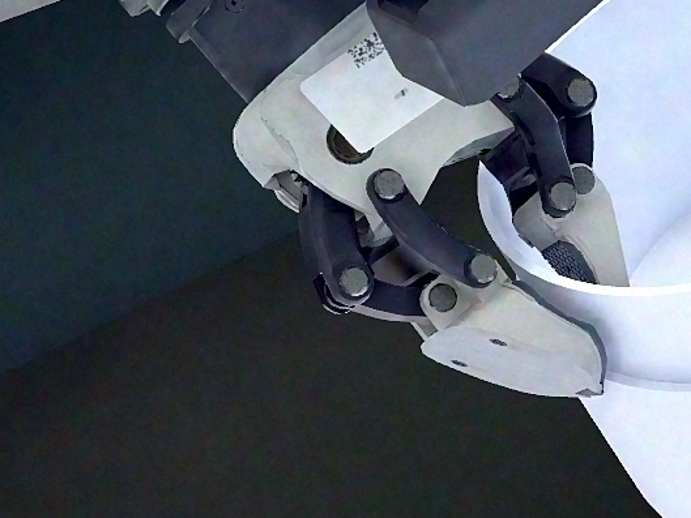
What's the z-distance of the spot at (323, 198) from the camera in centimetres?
77.7

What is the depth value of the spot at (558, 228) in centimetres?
78.8

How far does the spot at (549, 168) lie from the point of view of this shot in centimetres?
78.3

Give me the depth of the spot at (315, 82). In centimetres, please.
77.5

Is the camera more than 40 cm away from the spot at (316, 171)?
Yes.

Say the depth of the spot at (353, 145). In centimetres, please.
77.4

